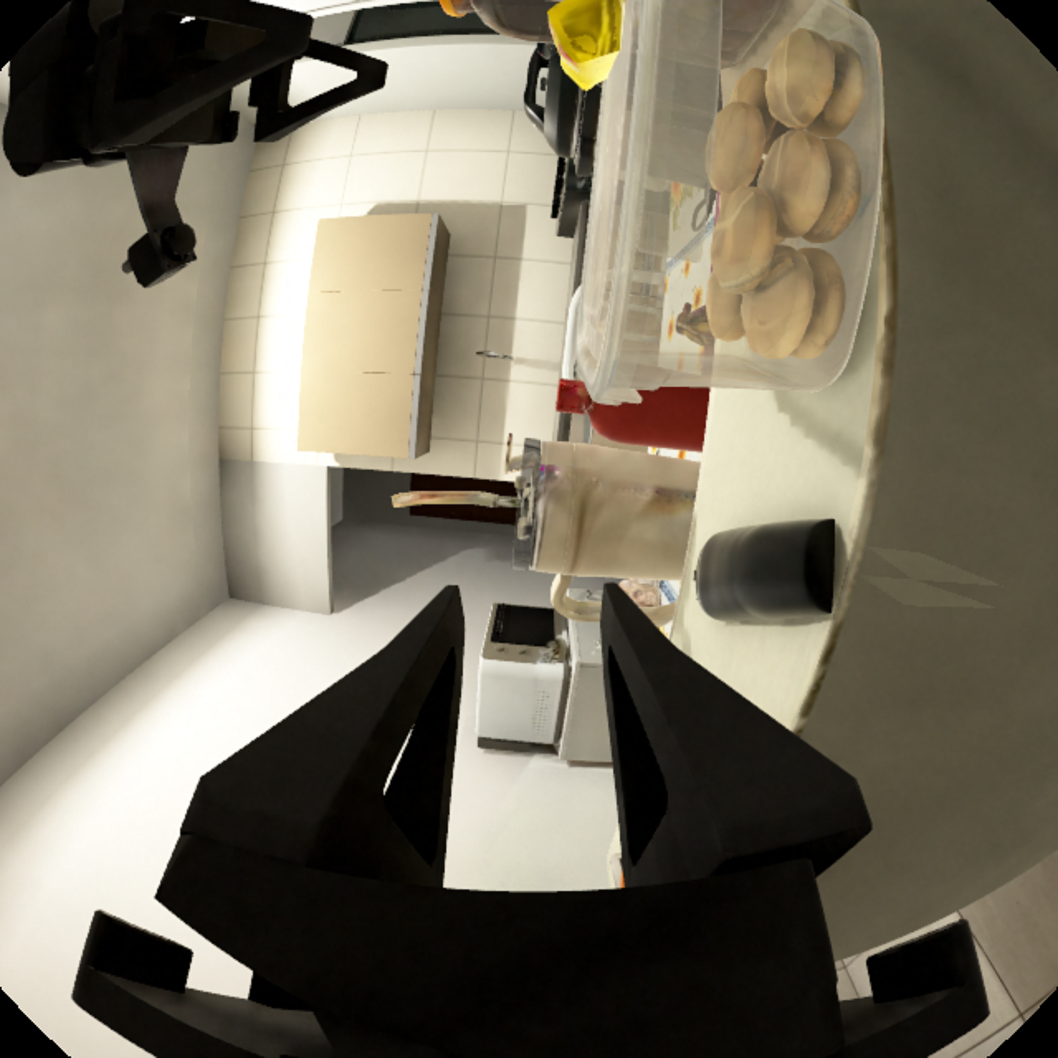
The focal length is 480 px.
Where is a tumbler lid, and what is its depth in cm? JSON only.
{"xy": [529, 500], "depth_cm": 32.9}
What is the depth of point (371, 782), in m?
0.054
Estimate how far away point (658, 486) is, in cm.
33.6
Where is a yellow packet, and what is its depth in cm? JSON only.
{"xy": [586, 55], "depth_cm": 11.0}
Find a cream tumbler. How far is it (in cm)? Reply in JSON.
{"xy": [589, 490], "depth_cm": 33.1}
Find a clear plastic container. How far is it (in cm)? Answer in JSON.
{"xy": [633, 209], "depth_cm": 9.9}
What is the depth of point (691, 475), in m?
0.345
